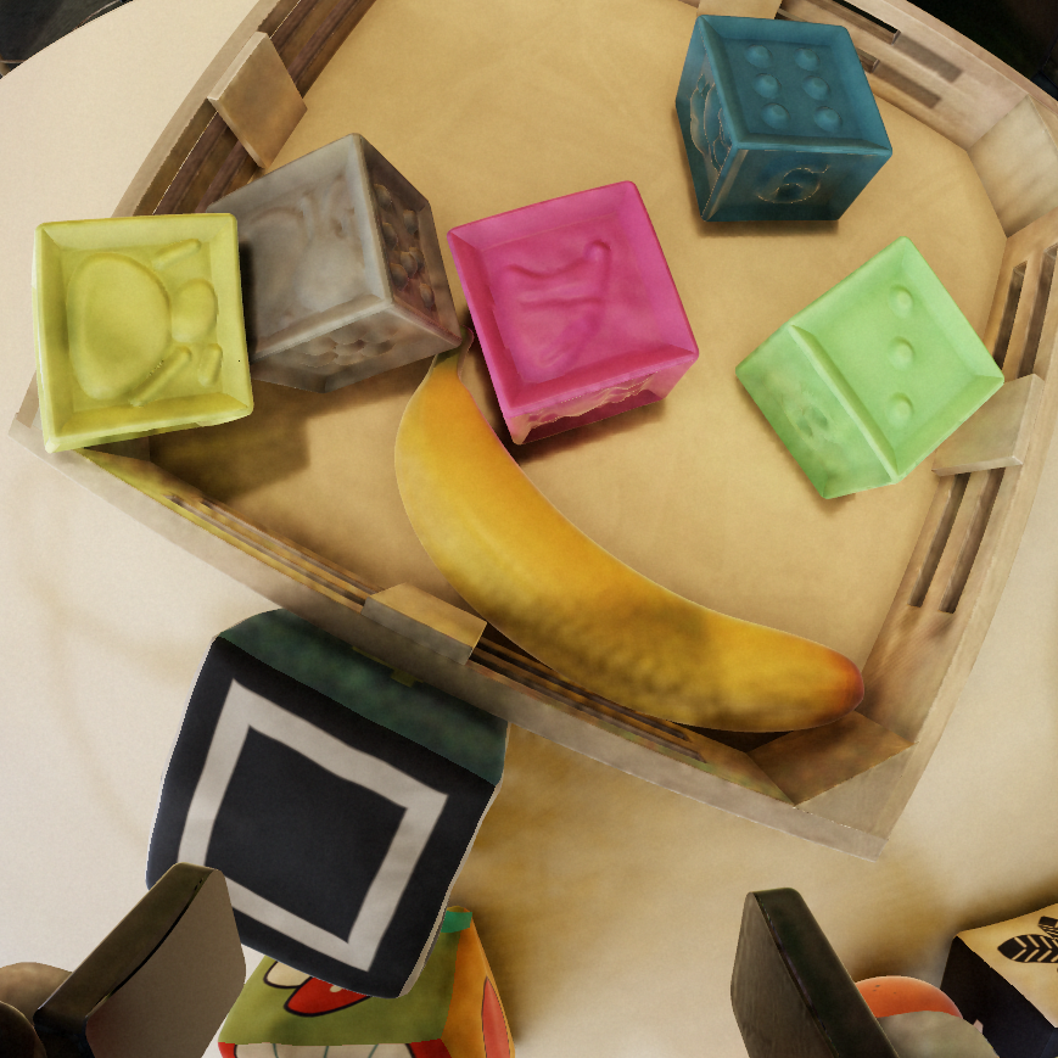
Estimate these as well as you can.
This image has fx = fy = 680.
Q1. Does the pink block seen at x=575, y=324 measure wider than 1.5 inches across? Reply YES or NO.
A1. YES

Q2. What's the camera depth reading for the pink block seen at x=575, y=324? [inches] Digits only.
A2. 6.7

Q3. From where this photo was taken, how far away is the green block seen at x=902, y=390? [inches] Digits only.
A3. 6.7

